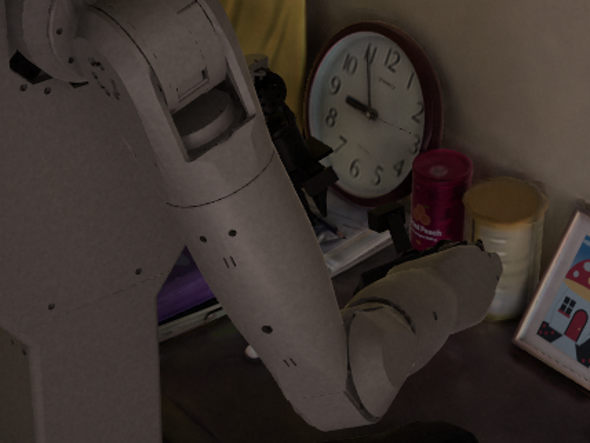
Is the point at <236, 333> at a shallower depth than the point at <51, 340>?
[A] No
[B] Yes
[A]
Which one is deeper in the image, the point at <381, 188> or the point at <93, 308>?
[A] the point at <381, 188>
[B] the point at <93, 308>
[A]
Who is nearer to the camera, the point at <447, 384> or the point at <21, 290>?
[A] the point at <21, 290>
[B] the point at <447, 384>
[A]
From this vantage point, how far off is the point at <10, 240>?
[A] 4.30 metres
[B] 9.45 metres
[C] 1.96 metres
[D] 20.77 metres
[C]
